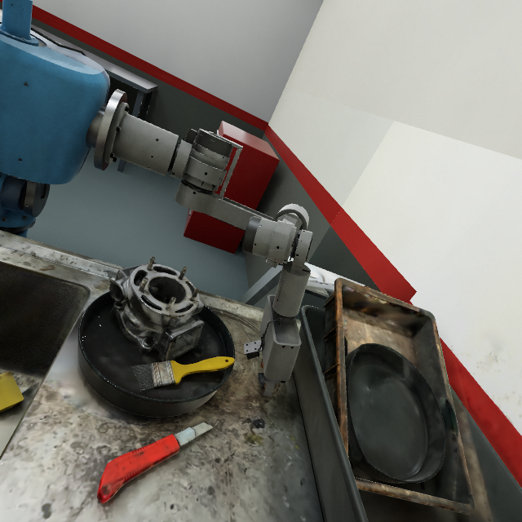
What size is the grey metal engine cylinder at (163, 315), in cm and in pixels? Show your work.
Real span ≈ 18.3 cm
Edge pixels: (137, 265), (183, 353)
Span in the image = sqrt((183 - 137)^2 + (353 - 265)^2) = 99 px
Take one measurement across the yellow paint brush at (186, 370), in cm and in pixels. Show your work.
Real span ≈ 16.4 cm
Edge pixels: (136, 378), (233, 363)
Span in the image = sqrt((233 - 136)^2 + (378 - 363)^2) = 98 px
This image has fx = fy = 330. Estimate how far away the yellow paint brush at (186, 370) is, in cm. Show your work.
Distance = focal length * real span / span in the image = 330 * 16.4 / 98 = 55.2 cm
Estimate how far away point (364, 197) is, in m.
1.468
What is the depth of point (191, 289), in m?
0.617
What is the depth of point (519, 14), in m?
1.003
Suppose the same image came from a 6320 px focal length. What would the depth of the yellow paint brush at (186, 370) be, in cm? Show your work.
Distance = focal length * real span / span in the image = 6320 * 16.4 / 98 = 1057.6 cm
